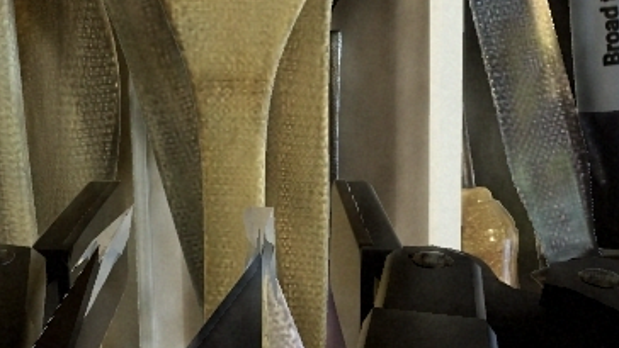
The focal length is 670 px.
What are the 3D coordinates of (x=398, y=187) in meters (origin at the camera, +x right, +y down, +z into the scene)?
(0.033, 0.005, 0.257)

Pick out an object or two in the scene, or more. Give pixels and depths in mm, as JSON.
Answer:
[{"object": "knife", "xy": [509, 56], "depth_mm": 246}]

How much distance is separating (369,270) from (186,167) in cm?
12.3

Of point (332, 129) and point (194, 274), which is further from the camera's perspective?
point (332, 129)

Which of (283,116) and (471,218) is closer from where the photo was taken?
(283,116)

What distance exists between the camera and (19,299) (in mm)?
72

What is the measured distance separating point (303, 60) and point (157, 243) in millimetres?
79

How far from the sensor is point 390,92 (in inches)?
10.08

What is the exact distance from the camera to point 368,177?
0.264m

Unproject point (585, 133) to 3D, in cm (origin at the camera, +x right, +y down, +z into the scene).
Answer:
(10.1, -1.5, 25.5)

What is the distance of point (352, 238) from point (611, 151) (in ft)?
0.598

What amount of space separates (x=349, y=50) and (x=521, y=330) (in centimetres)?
18.7

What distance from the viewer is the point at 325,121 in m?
0.210

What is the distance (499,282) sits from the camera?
0.092 m

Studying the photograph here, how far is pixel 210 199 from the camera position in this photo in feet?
0.628

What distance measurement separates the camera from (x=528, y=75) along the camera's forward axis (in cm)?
24.6

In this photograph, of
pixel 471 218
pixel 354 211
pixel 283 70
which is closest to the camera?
pixel 354 211

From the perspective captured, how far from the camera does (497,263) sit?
0.799ft
